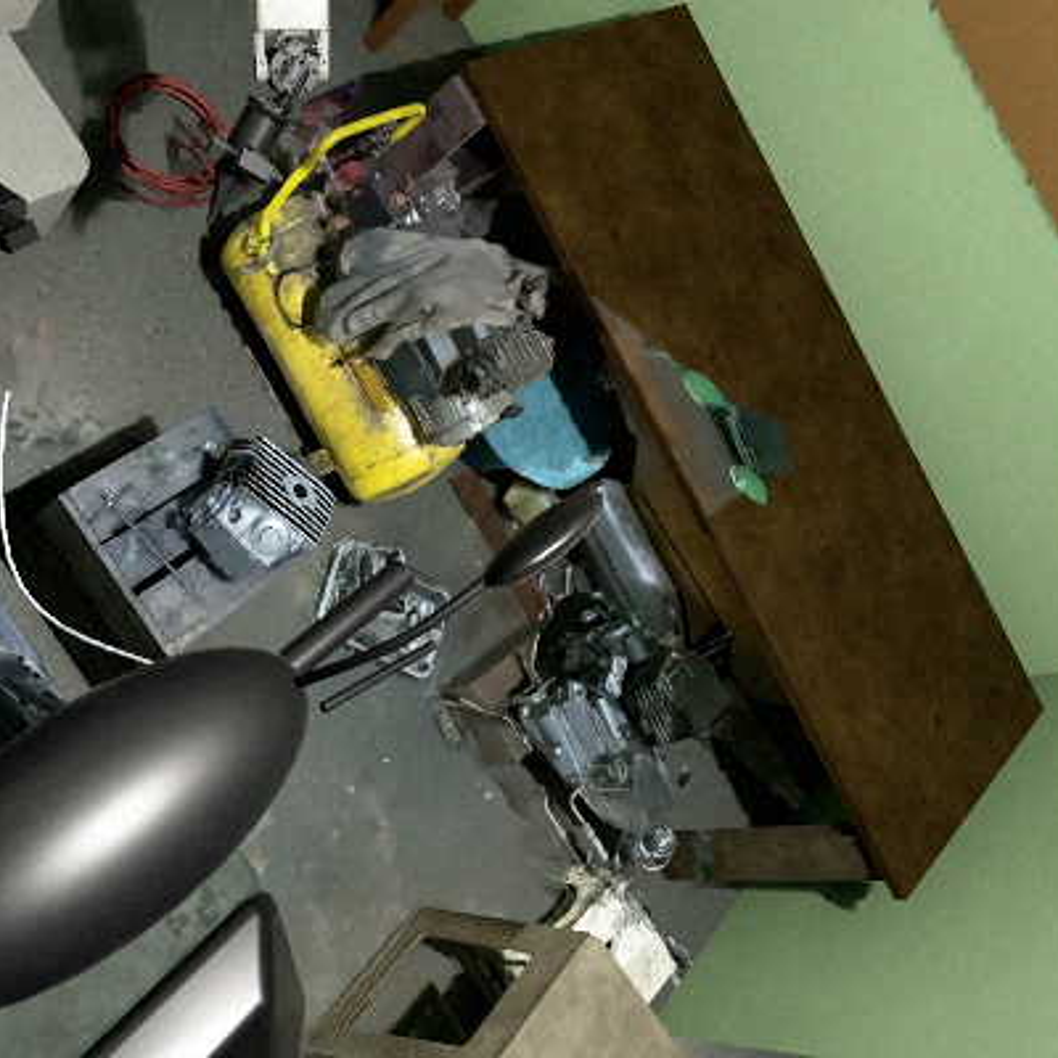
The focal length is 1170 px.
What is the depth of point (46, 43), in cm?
214.0
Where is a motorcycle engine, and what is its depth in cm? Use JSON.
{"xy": [572, 726], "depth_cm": 214.1}
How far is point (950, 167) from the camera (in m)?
2.229
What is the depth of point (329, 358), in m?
2.015
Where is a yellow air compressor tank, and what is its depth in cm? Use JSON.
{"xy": [411, 416], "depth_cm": 201.9}
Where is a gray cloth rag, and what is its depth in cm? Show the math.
Location: (482, 292)
Opposite edges: (322, 294), (544, 294)
Apparent size = 544 - 322 = 222 px
Actual size ≈ 35.9 cm
Depth = focal length · actual size / apparent size = 1170 · 35.9 / 222 = 189.2 cm
